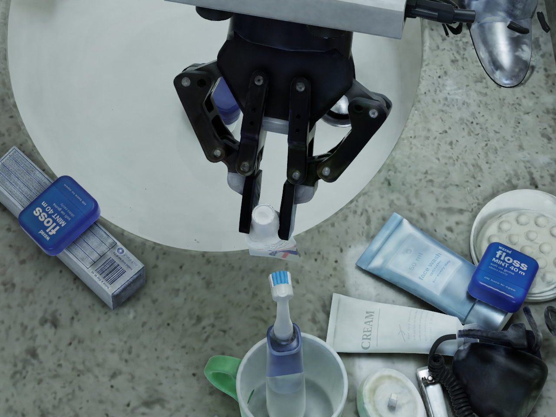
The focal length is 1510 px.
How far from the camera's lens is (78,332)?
1.135m

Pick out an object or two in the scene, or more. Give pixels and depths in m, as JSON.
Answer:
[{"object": "long box", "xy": [91, 260], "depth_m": 1.129}, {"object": "blue floss pack", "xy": [46, 220], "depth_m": 1.125}, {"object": "black corded shaver", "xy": [504, 378], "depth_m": 1.084}, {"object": "small white tube", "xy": [279, 248], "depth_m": 0.971}, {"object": "blue floss container", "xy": [500, 271], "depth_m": 1.119}]

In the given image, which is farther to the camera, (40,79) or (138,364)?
(40,79)

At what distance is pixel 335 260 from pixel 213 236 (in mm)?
163

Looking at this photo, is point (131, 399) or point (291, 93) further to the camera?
point (131, 399)

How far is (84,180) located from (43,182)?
0.461 ft

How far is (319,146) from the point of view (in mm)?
1368

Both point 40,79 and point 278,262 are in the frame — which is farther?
point 40,79

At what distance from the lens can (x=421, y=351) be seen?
3.652 ft

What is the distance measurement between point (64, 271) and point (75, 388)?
95mm

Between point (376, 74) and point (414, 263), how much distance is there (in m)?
0.303

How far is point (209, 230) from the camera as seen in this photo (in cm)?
129.7

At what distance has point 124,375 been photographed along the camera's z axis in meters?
1.120

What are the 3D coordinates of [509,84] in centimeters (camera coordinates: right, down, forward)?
(18.8, -10.0, 122.7)

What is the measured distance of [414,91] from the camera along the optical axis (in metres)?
1.367

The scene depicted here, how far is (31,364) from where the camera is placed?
44.23 inches

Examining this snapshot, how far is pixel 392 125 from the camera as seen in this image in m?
1.370

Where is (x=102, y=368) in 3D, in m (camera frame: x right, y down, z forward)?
(-0.130, 0.119, 1.123)
